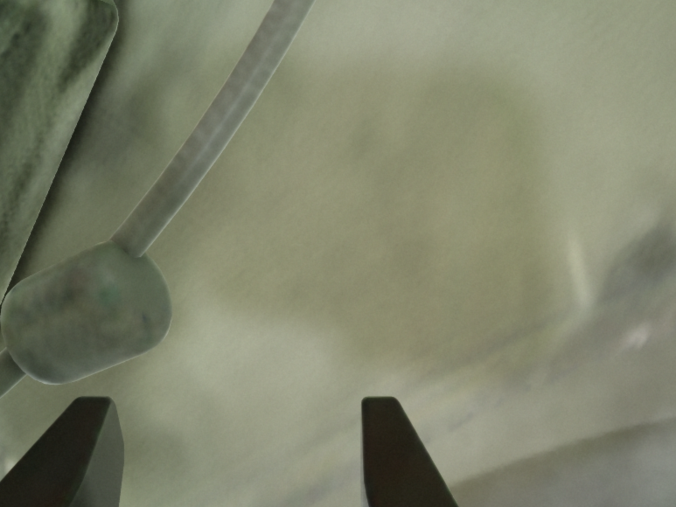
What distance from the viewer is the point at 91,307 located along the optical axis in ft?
0.504

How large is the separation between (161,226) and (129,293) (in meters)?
0.012

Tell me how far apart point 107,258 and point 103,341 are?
0.044 ft

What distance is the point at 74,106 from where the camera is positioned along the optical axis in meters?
0.252

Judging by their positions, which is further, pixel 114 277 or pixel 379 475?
pixel 114 277

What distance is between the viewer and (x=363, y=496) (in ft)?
0.325

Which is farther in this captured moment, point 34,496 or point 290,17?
point 290,17

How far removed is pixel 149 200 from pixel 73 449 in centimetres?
6.6

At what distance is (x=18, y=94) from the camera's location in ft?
0.778

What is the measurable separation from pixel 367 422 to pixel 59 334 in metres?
0.071

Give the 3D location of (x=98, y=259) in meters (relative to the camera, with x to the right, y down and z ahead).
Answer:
(-0.038, 0.001, 0.157)

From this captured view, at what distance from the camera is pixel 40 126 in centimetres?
24.8

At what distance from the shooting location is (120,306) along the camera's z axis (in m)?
0.156

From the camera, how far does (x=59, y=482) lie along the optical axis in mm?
97

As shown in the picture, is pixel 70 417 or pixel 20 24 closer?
pixel 70 417

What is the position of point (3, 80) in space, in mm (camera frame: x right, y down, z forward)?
(-79, -41, 232)

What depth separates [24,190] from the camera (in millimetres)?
255
